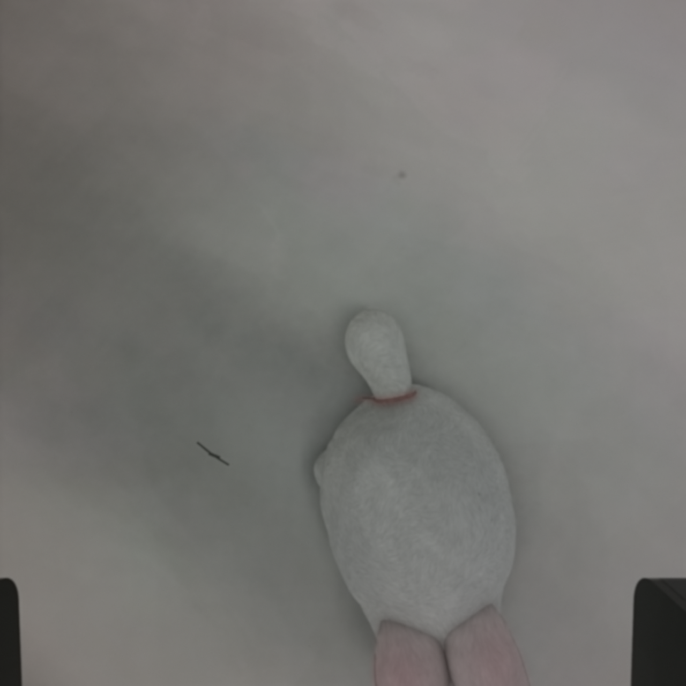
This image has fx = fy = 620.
(1) Please report the distance between the lens and point column 479, row 446. Answer in centimetres. Leave out the unit.
Solution: 23.8
(2) What is the depth value of the white rabbit doll at column 420, row 567 (centimetres)? Leave out the unit.
Solution: 22.4
(3) Less than 40 centimeters between the lens and point column 459, row 426?
Solution: Yes.
(4) please estimate depth for point column 395, row 610
Answer in centimetres. Leave out the unit.
Solution: 23.3
(5) what depth is point column 435, row 509 at
Answer in centimetres. Leave out the unit.
Solution: 22.3
(6) Find the depth of point column 499, row 682. Answer in centimetres. Leave out the unit.
Solution: 22.2
(7) At what distance from the camera does point column 422, row 615 appear (centimetres)? Leave out the unit.
Solution: 23.0
(8) Estimate how far the white rabbit doll at column 420, row 567 lies from point column 499, row 682 in the physical scene. Answer in centimetres. Leave out the unit.
Solution: 4.9
